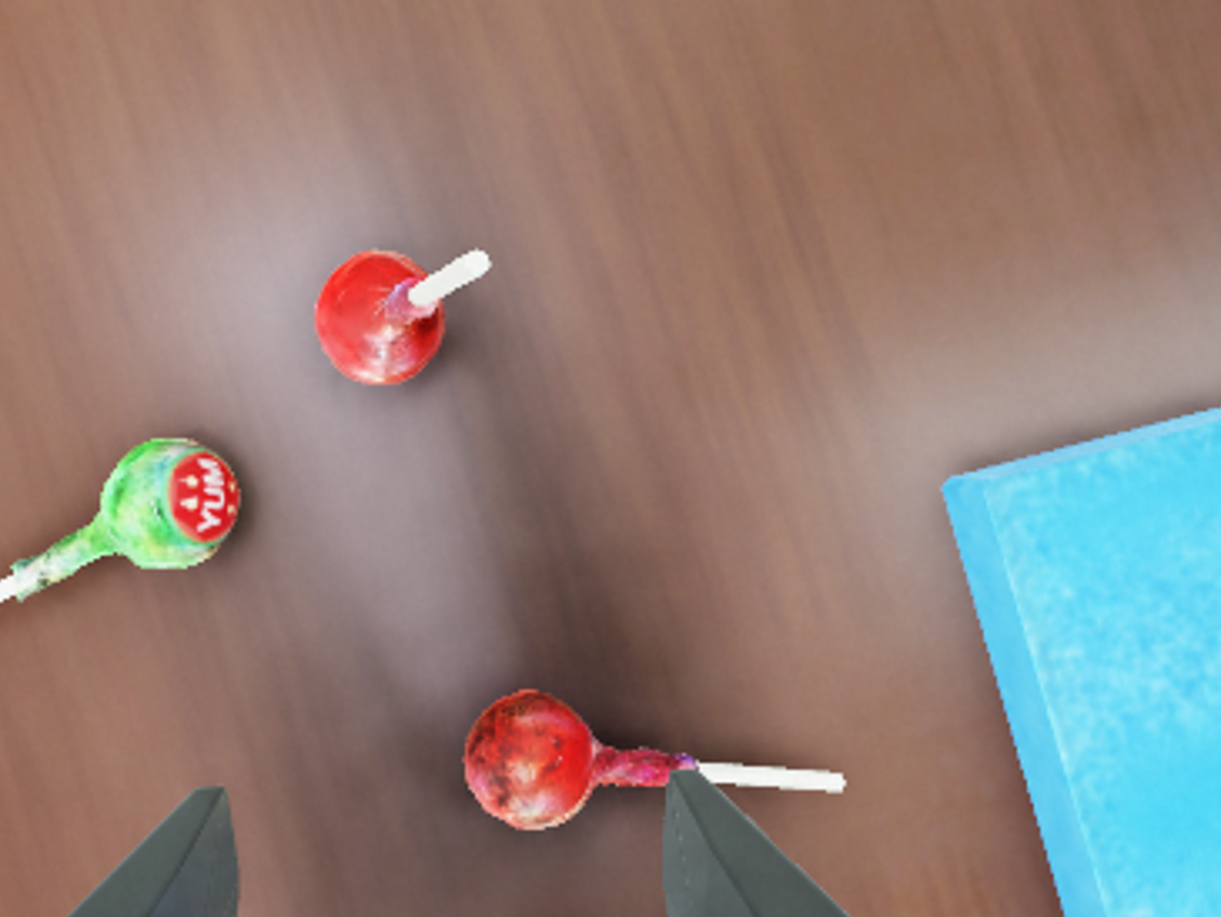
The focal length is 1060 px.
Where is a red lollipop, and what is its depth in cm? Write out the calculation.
Location: (369, 302)
Opposite edges: (401, 254), (401, 380)
Size in the image = 380 − 254 = 126 px
Actual size ≈ 2.5 cm
Depth = focal length × actual size / size in the image = 1060 × 2.5 / 126 = 21.0 cm
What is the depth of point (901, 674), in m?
0.23
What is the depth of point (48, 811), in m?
0.22
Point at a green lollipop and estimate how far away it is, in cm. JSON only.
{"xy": [199, 493], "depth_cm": 20.1}
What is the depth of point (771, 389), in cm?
22.9
